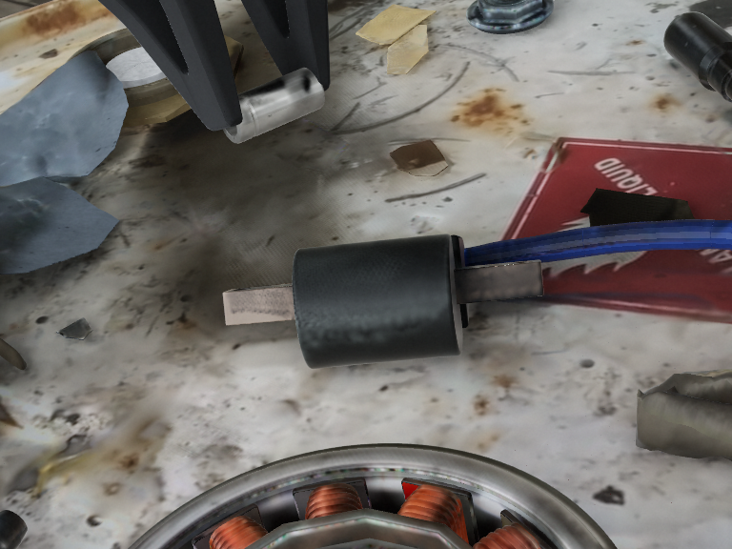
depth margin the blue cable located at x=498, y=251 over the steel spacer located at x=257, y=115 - 8cm
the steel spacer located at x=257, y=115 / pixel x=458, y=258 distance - 9cm
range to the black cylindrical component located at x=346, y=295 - 36cm
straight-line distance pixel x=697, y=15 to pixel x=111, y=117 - 23cm
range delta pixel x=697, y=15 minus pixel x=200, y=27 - 20cm
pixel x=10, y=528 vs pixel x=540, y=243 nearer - pixel x=10, y=528
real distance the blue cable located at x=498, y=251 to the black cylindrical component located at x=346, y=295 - 5cm
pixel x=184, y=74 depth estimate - 30cm
